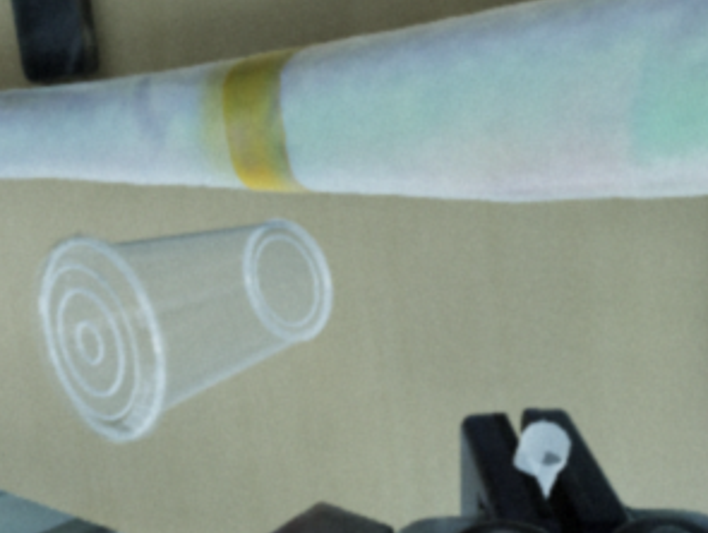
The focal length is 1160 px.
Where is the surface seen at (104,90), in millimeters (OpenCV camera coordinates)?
(-124, -88, 567)

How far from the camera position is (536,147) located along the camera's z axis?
1.199 ft

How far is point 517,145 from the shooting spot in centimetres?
37.1

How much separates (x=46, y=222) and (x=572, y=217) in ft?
1.318

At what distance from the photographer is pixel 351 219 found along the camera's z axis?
549 millimetres

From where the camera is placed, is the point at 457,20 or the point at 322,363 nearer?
the point at 457,20

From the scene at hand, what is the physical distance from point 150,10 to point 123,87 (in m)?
0.084

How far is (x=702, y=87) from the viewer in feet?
1.054

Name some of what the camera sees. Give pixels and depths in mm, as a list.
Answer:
- phone [49,46]: 680 mm
- clear plastic cup [236,284]: 520 mm

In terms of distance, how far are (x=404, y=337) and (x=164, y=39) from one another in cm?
21.3

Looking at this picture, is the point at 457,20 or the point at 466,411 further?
the point at 466,411

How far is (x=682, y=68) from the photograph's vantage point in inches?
12.79

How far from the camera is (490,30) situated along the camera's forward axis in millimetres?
378

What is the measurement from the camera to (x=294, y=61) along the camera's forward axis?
458 mm

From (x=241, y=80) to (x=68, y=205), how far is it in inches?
11.06

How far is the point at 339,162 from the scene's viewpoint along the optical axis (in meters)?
0.439

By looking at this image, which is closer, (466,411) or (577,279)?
(577,279)

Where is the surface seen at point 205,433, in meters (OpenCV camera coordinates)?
(-0.087, 0.098, 0.672)
